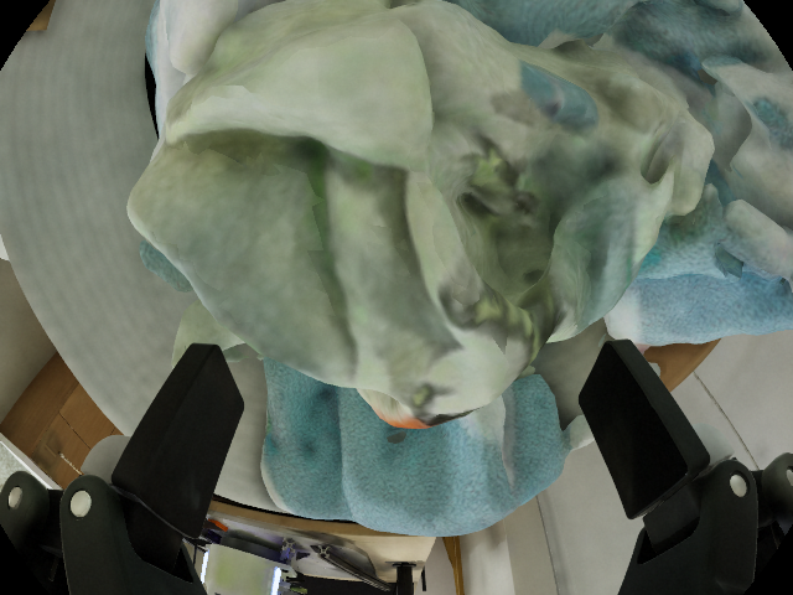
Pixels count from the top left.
Query: Side of point (665, 79) with respect to the end effector: left or right? Answer in a sentence.
Result: That's right.
Query: what move, relative to the hand itself, reaches point (335, 470)
I need it in meters. Answer in a sentence.
Result: It needs 0.042 metres left, 0.125 metres down and 0.030 metres forward.
Query: What's the left-right, up-down, front-back correction to get the jaws on point (374, 470) (meters)? Tell me briefly.
Result: Estimate: 0.017 metres left, 0.110 metres down and 0.023 metres forward.
Query: How far must the end effector move forward until its tips are level with point (665, 79) (meters)? Tell me briefly.
Result: Roughly 0.043 metres.
